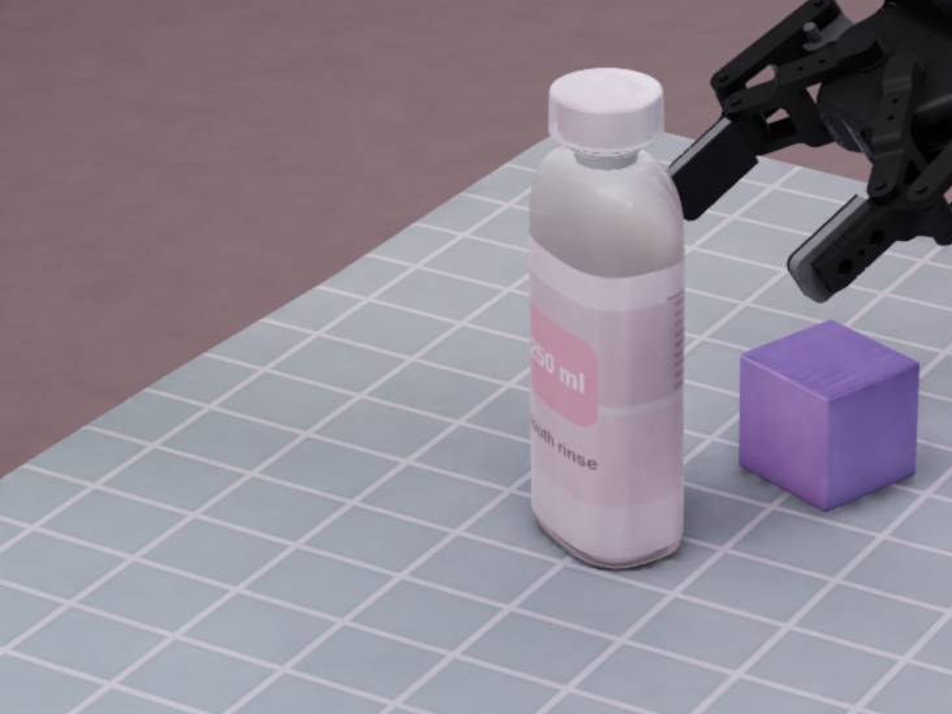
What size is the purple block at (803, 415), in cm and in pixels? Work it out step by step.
True size ~ 6.9 cm
Edges: (739, 414), (917, 417)
Size in pixels = sqrt((917 - 739)**2 + (417 - 414)**2) = 178 px
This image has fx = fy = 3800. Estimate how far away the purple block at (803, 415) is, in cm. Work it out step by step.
Distance = focal length * true size / size in pixels = 3800 * 6.9 / 178 = 147.3 cm
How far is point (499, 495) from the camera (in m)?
1.473
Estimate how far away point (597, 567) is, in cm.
142.2
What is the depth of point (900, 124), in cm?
139.4
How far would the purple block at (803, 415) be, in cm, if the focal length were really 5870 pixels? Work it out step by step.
Distance = focal length * true size / size in pixels = 5870 * 6.9 / 178 = 227.5 cm
